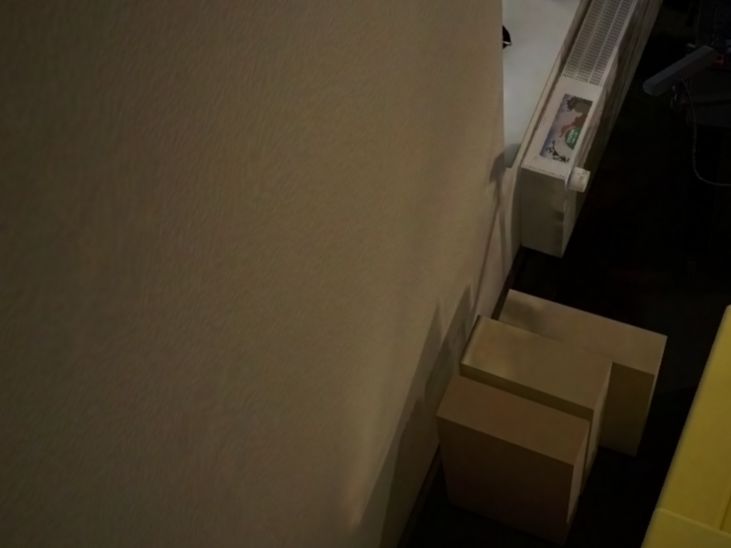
How far does the camera sit from the brown carton seen at [493, 434]? Use metres. Just the number.
3.10

Checking: how far is the point at [687, 78] from my camera right now? Use metres. Just the number.
2.93

Check whether the distance from the camera to the point at [325, 7] is below 1 m. (Y/N)
N.

How long would a straight line from the point at [458, 444] to the brown carton seen at [493, 434] be? Use metres. Just the number.
0.18

Give me the depth of the point at [367, 350]. Use metres. Just the number.
2.61

